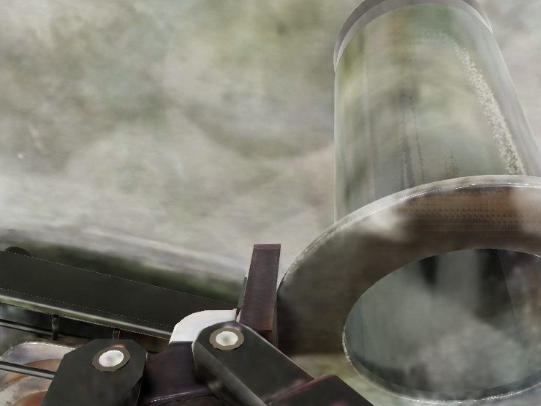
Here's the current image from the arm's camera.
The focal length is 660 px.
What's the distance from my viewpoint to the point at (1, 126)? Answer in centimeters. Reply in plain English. The point at (1, 126) has a depth from the camera of 29.0 centimeters.
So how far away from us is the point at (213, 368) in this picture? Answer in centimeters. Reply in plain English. The point at (213, 368) has a depth from the camera of 10.6 centimeters.
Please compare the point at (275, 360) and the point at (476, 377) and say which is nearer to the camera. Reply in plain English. Looking at the point at (275, 360) and the point at (476, 377), the camera sits closer to the point at (275, 360).
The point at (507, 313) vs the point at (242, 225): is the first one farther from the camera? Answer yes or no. no
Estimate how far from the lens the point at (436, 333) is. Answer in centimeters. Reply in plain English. The camera sees the point at (436, 333) at a depth of 17.2 centimeters.
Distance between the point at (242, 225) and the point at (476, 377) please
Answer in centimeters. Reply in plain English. The estimated distance from the point at (476, 377) to the point at (242, 225) is 17.4 centimeters.
